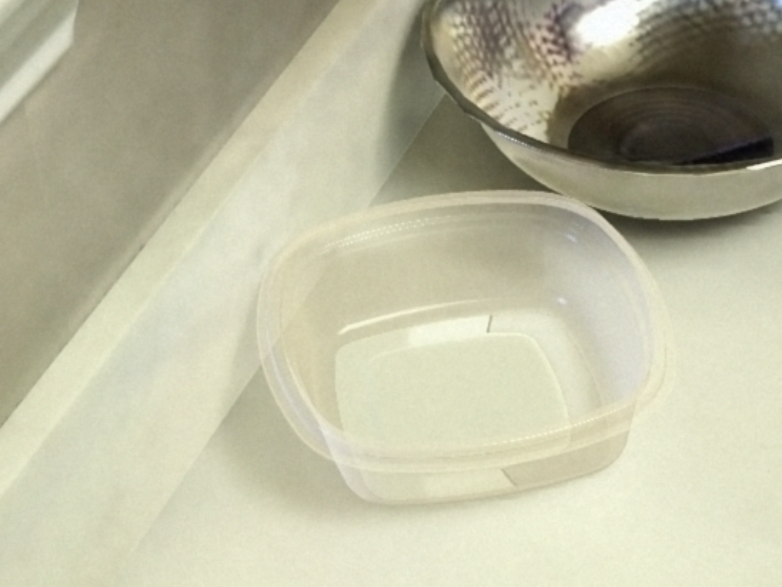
Would the clear container at (368,403) go between two walls 0.1 meters apart? (yes/no)
Answer:
no
What is the distance between the camera and the clear container at (368,403), in meters? Leave out the unit.
Answer:
0.977
